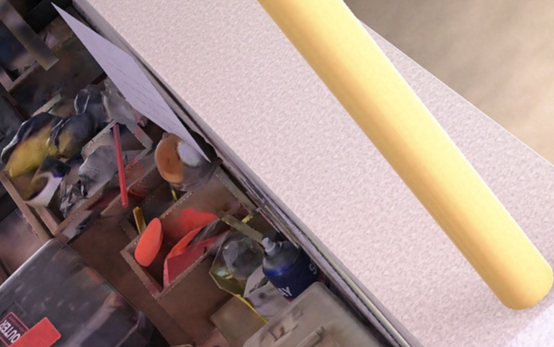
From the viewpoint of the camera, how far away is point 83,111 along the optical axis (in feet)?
12.38

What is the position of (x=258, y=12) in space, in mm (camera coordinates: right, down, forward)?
(-18, -158, 2104)

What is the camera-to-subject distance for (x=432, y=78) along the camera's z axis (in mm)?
1827

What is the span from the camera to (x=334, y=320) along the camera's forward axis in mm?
2818

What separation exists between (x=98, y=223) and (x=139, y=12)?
127.1 cm

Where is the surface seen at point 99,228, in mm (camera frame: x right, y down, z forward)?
(-291, 89, 3507)

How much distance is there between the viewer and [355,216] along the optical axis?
1.75 metres

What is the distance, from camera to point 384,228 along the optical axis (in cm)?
171.0

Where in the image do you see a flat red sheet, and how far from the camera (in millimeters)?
[30,345], 3200 millimeters

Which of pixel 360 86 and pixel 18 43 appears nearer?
pixel 360 86

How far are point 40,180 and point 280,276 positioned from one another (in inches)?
31.07

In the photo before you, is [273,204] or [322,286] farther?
[322,286]

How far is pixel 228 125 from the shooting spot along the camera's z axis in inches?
77.95

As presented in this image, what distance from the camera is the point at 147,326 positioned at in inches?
125.88

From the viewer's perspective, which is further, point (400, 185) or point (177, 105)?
point (177, 105)

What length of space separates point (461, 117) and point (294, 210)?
16.6 centimetres

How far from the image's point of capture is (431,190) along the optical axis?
1464mm

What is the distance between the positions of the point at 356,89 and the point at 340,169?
15.69 inches
